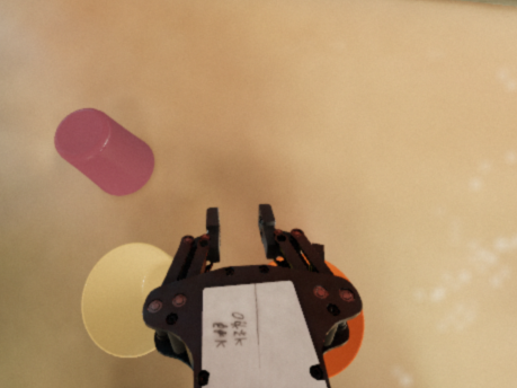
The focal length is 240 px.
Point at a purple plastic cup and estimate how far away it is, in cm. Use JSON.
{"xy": [97, 133], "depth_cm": 22.6}
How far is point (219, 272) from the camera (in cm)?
11.5
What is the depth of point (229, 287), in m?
0.108
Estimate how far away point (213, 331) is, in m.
0.092
